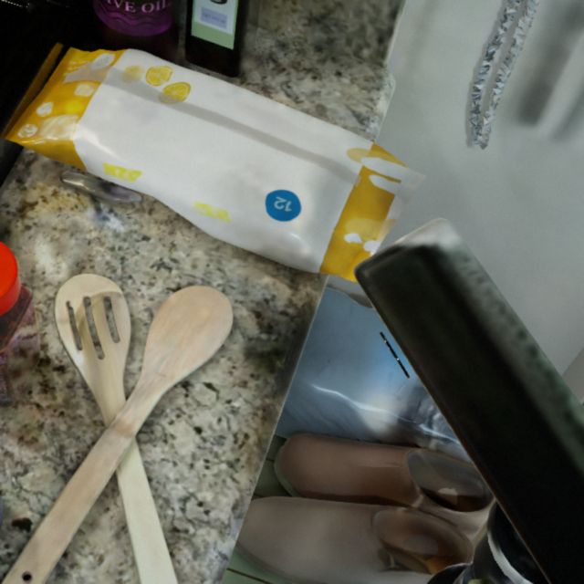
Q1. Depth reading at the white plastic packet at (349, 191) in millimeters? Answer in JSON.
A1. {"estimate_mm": 914}

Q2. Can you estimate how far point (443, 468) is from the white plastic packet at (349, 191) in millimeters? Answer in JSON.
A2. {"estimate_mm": 406}

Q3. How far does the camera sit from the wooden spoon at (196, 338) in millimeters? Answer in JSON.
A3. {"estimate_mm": 865}

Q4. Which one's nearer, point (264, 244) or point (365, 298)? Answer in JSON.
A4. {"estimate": "point (264, 244)"}

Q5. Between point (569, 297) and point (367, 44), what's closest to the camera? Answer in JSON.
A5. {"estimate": "point (367, 44)"}

